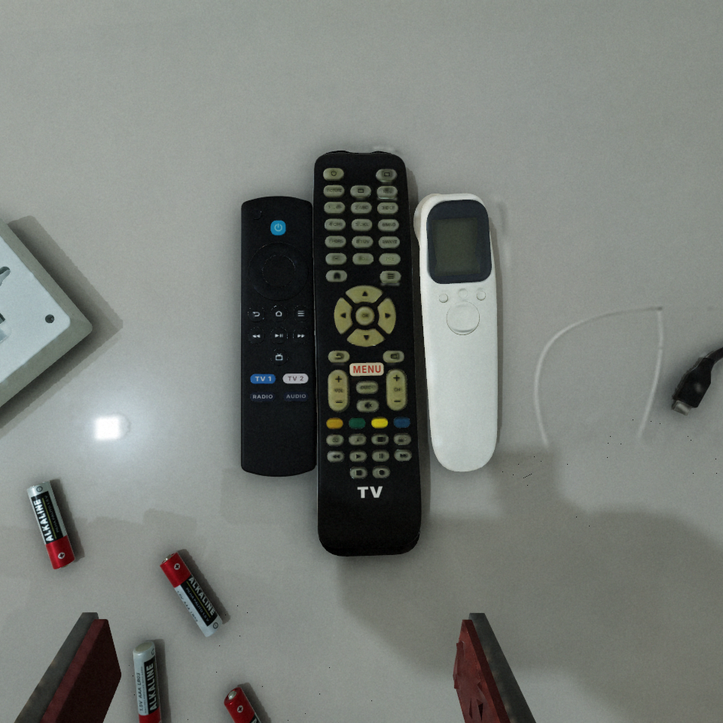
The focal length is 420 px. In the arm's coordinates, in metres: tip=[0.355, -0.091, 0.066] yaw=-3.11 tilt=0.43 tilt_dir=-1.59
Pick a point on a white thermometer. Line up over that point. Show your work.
White thermometer: at (468, 422)
Spot straight below the gripper: (295, 509)
Offset right in the image ≈ 0.086 m
Offset up in the image ≈ 0.048 m
Image right, in the arm's axes = (cos(yaw), sin(yaw)) = (cos(-3.11), sin(-3.11)) = (-1.000, -0.032)
Image up, in the arm's axes = (-sin(yaw), cos(yaw)) = (0.032, -1.000)
Move = offset right · image right + offset up · image up = 0.086 · (-1.000, -0.032) + 0.048 · (0.032, -1.000) = (-0.084, -0.051) m
Goal = tip + move = (0.355, -0.091) + (-0.084, -0.051) = (0.271, -0.142) m
Distance to move = √((-0.084)² + (-0.051)²) = 0.098 m
Lined up before moving (within 0.02 m)? 0.098 ≥ 0.02, so no
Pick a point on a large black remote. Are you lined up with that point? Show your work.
Large black remote: at (385, 404)
Spot straight below the gripper: (295, 509)
Offset right in the image ≈ 0.045 m
Offset up in the image ≈ 0.057 m
Image right, in the arm's axes = (cos(yaw), sin(yaw)) = (cos(-3.11), sin(-3.11)) = (-1.000, -0.032)
Image up, in the arm's axes = (-sin(yaw), cos(yaw)) = (0.032, -1.000)
Move = offset right · image right + offset up · image up = 0.045 · (-1.000, -0.032) + 0.057 · (0.032, -1.000) = (-0.043, -0.058) m
Goal = tip + move = (0.355, -0.091) + (-0.043, -0.058) = (0.312, -0.149) m
Distance to move = √((-0.043)² + (-0.058)²) = 0.072 m
Lined up (within 0.02 m)? 0.072 ≥ 0.02, so no
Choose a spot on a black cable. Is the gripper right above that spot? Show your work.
Black cable: at (697, 383)
Spot straight below the gripper: (295, 509)
Offset right in the image ≈ 0.215 m
Offset up in the image ≈ 0.067 m
Image right, in the arm's axes = (cos(yaw), sin(yaw)) = (cos(-3.11), sin(-3.11)) = (-1.000, -0.032)
Image up, in the arm's axes = (-sin(yaw), cos(yaw)) = (0.032, -1.000)
Move = offset right · image right + offset up · image up = 0.215 · (-1.000, -0.032) + 0.067 · (0.032, -1.000) = (-0.213, -0.074) m
Goal = tip + move = (0.355, -0.091) + (-0.213, -0.074) = (0.142, -0.165) m
Distance to move = √((-0.213)² + (-0.074)²) = 0.225 m
Lined up (within 0.02 m)? 0.225 ≥ 0.02, so no
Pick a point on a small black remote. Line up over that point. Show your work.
Small black remote: at (266, 419)
Spot straight below the gripper: (295, 509)
Offset right in the image ≈ -0.014 m
Offset up in the image ≈ 0.049 m
Image right, in the arm's axes = (cos(yaw), sin(yaw)) = (cos(-3.11), sin(-3.11)) = (-1.000, -0.032)
Image up, in the arm's axes = (-sin(yaw), cos(yaw)) = (0.032, -1.000)
Move = offset right · image right + offset up · image up = -0.014 · (-1.000, -0.032) + 0.049 · (0.032, -1.000) = (0.016, -0.049) m
Goal = tip + move = (0.355, -0.091) + (0.016, -0.049) = (0.371, -0.140) m
Distance to move = √(0.016² + (-0.049)²) = 0.052 m
Lined up before moving (within 0.02 m)? 0.052 ≥ 0.02, so no
